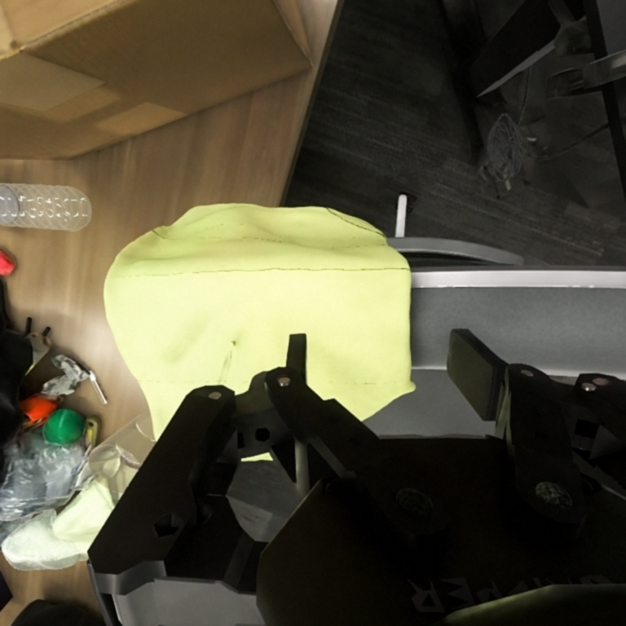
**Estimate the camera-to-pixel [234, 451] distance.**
11.3 centimetres

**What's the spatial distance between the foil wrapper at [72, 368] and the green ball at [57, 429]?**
10.6 centimetres

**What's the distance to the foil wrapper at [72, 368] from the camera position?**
64.6 centimetres

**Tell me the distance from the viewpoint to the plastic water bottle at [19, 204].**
50.6 centimetres

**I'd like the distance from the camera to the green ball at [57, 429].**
64.8 centimetres

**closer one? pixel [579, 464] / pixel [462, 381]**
Pixel [579, 464]

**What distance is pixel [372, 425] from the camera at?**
78.2 centimetres

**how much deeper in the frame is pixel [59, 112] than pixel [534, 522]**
28.8 centimetres

